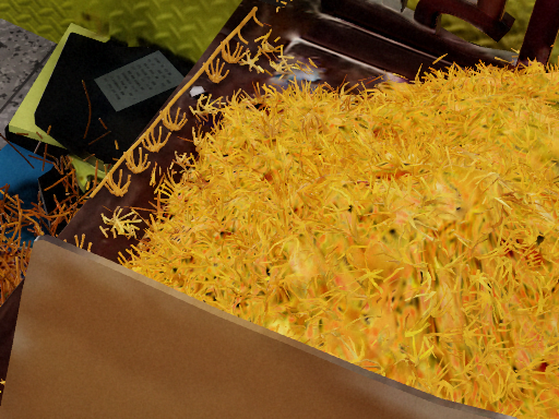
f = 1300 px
dist the point at (181, 207) to the pale yellow floret near (116, 222) in centimetres?
5.6
At what distance from the camera does the pale yellow floret near (116, 222) appear in centimetres?
109.5
What's the distance from my viewpoint to the golden-yellow floret near (171, 124) in centimetres?
117.5
